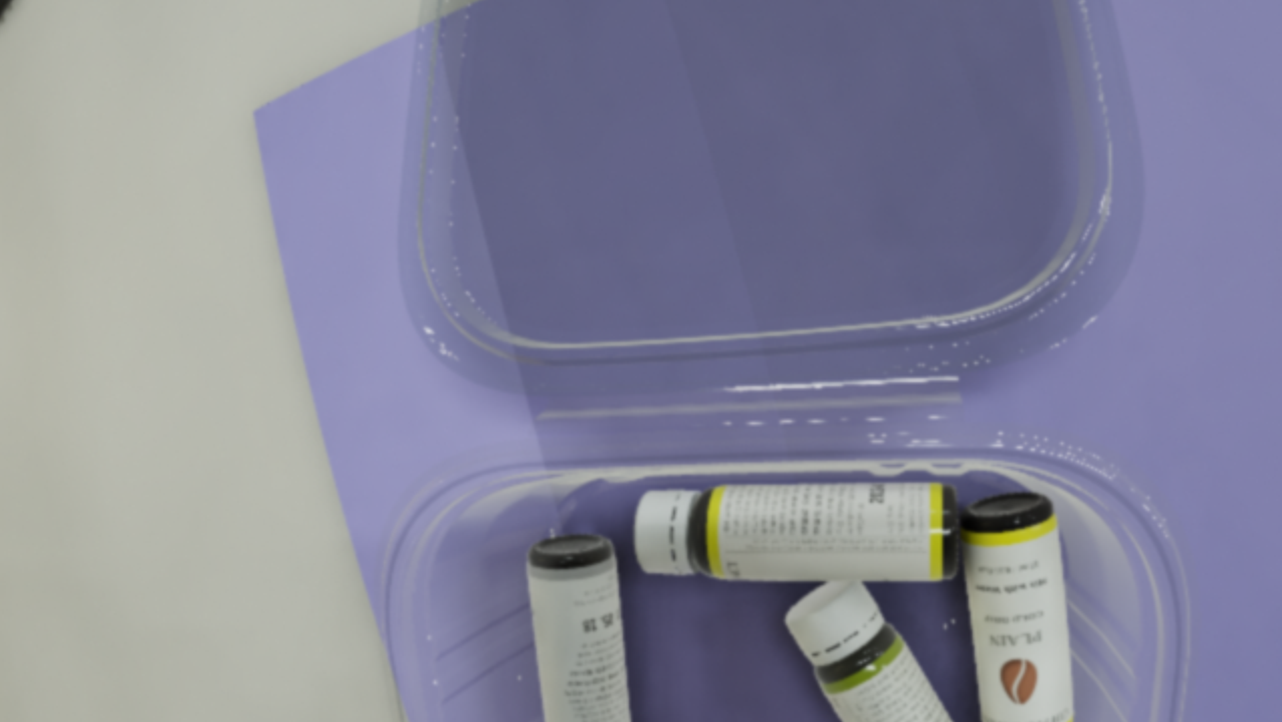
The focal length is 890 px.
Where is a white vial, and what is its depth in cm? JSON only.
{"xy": [573, 704], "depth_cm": 23.0}
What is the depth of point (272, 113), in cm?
26.5
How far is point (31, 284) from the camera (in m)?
0.324
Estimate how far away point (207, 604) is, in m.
0.310
